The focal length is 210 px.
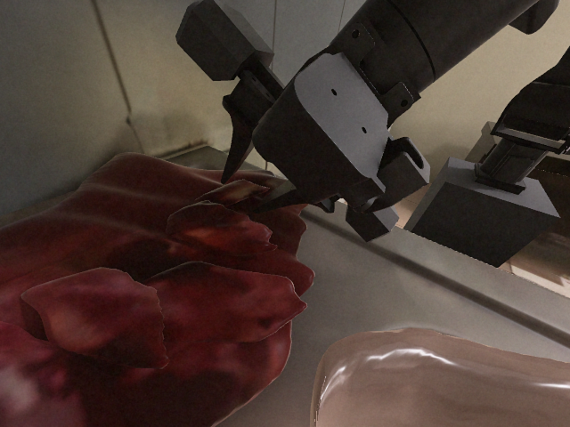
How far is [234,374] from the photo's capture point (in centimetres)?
10.2

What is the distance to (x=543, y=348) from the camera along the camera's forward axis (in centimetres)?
17.7

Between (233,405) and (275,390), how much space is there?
4.5cm

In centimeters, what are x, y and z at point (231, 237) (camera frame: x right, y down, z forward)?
(-4.0, 1.8, 14.9)

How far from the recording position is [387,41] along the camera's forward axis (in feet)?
0.33

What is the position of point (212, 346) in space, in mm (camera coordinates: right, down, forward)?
(-38, 69, 106)

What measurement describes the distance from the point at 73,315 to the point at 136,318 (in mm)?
30

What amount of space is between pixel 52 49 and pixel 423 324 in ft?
1.40

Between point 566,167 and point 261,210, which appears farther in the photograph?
point 566,167

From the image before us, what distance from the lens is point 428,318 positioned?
185 mm

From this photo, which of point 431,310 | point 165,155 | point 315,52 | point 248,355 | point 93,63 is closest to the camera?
point 248,355

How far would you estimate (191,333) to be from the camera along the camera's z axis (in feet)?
0.34

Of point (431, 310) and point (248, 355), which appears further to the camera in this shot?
point (431, 310)

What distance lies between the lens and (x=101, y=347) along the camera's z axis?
8.9 centimetres

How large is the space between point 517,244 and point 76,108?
64.3 cm

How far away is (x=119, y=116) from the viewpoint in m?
0.26

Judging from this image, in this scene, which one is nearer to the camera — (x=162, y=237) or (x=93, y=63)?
(x=162, y=237)

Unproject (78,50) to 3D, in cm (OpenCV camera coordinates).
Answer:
(-21.8, -17.2, 20.6)

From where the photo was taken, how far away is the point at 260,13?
0.37 meters

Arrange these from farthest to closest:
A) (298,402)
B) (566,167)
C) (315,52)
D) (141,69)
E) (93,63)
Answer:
(566,167) > (315,52) > (141,69) > (93,63) > (298,402)

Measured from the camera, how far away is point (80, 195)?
19.8 cm

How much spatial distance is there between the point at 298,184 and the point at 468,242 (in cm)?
44.2

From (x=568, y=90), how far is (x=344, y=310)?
369 mm
